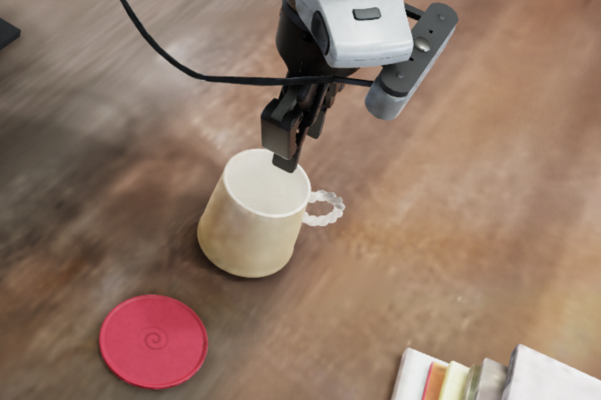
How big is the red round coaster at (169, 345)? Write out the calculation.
Real size ≈ 8.8 cm
Edge pixels: (99, 341), (208, 341)
Apparent size = 208 - 99 = 109 px
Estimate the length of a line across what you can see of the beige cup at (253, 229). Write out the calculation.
Real size ≈ 11.4 cm
Edge pixels: (223, 269), (301, 167)
Apparent size = √((301 - 223)² + (269 - 167)²) = 128 px
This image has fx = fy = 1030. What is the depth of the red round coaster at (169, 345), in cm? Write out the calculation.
Distance from the camera = focal length × real size / apparent size = 1030 × 8.8 / 109 = 83.2 cm
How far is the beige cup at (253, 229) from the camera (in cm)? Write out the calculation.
Distance from the camera = focal length × real size / apparent size = 1030 × 11.4 / 128 = 91.7 cm
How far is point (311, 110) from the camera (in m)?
0.85
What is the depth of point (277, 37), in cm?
81.9
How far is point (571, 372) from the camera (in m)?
0.88
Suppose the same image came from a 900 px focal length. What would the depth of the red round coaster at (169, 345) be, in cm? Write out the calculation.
Distance from the camera = focal length × real size / apparent size = 900 × 8.8 / 109 = 72.7 cm
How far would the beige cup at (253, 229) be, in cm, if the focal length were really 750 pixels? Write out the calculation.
Distance from the camera = focal length × real size / apparent size = 750 × 11.4 / 128 = 66.8 cm
